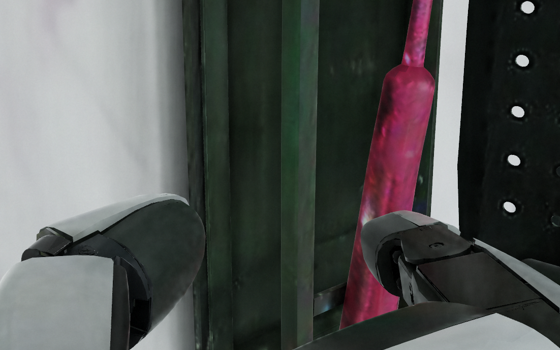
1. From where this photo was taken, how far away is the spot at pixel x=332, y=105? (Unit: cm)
around 41.2 centimeters
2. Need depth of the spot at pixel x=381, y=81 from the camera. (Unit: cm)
around 43.7 centimeters
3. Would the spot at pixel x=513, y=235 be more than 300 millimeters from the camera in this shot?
yes
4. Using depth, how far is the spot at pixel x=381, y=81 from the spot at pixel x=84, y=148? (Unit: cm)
around 18.4 centimeters
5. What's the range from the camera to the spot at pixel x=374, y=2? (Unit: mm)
around 417 millimeters
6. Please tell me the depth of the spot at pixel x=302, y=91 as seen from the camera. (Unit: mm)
around 285 millimeters
